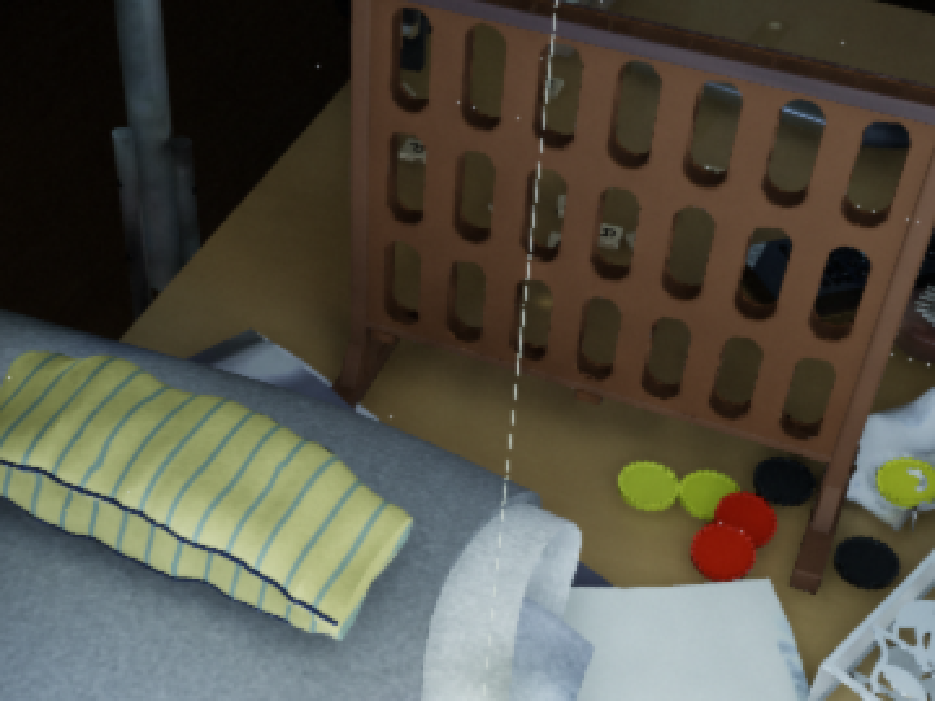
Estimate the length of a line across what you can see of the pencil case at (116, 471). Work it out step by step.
Actual size ≈ 7.2 cm
Edges: (87, 539), (156, 379)
Size in pixels = √((156 − 87)² + (539 − 379)²) = 174 px
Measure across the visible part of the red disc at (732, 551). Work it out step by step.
Actual size ≈ 3.1 cm
Edges: (691, 551), (755, 551)
Size in pixels = 755 − 691 = 64 px
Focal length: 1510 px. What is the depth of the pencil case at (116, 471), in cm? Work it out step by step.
Depth = focal length × actual size ÷ size in pixels = 1510 × 7.2 ÷ 174 = 62.5 cm
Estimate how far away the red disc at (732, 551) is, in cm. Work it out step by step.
Depth = focal length × actual size ÷ size in pixels = 1510 × 3.1 ÷ 64 = 73.1 cm
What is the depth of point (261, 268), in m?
0.902
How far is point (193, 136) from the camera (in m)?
2.297
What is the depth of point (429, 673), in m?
0.598
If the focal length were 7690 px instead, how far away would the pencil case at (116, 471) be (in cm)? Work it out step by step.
Depth = focal length × actual size ÷ size in pixels = 7690 × 7.2 ÷ 174 = 318.2 cm
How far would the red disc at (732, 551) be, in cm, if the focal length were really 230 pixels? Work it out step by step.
Depth = focal length × actual size ÷ size in pixels = 230 × 3.1 ÷ 64 = 11.1 cm
